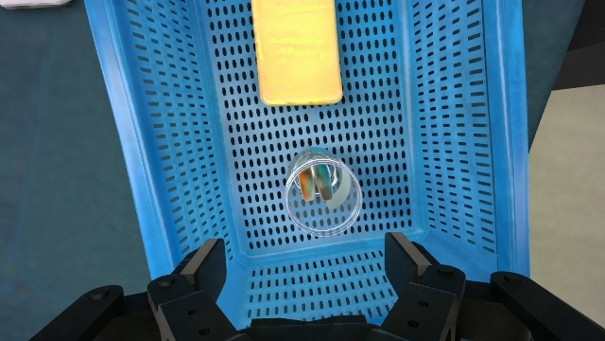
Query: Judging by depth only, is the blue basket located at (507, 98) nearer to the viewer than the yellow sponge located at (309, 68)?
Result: Yes.
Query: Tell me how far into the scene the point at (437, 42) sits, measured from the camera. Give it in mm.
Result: 254 millimetres.
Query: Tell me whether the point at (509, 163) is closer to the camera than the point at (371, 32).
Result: Yes.
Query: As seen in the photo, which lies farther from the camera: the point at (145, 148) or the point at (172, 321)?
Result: The point at (145, 148).
